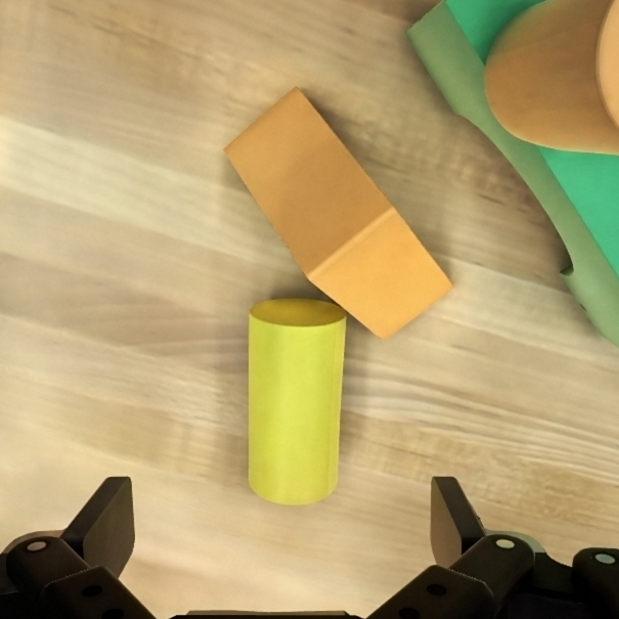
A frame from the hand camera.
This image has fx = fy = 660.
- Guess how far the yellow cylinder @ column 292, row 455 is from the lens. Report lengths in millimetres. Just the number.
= 259
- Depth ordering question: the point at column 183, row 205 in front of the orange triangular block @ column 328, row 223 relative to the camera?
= no
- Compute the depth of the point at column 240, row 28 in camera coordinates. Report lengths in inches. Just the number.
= 9.9
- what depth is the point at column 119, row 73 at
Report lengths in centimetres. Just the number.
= 25.4
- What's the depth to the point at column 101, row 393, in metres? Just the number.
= 0.292
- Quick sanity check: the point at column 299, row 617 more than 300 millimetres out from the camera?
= no
